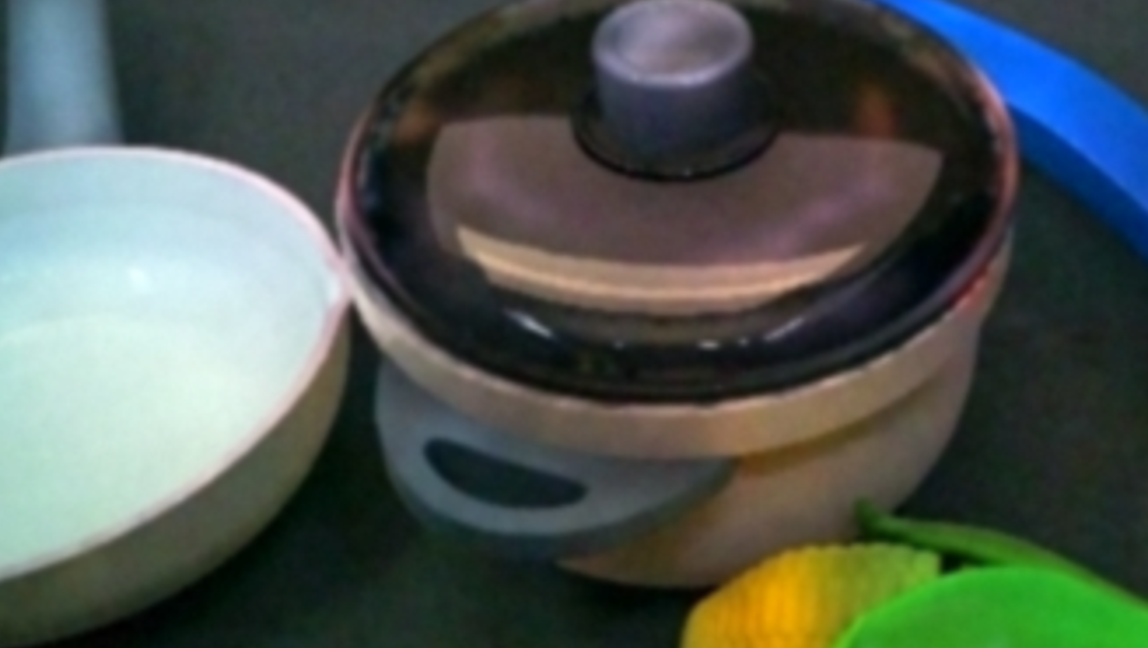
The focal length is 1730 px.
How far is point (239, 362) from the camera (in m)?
0.341
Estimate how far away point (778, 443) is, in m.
0.266
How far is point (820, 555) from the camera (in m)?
0.268
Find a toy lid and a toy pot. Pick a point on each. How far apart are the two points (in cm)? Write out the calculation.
Toy lid: at (614, 103), depth ≈ 28.2 cm
Toy pot: at (565, 464), depth ≈ 26.3 cm
Offset in the image plane ≈ 5.7 cm
Depth offset = 28.2 - 26.3 = 1.9 cm
Total distance = sqrt(offset in the image plane^2 + depth offset^2) = sqrt(5.7^2 + 1.9^2) = 6.0 cm
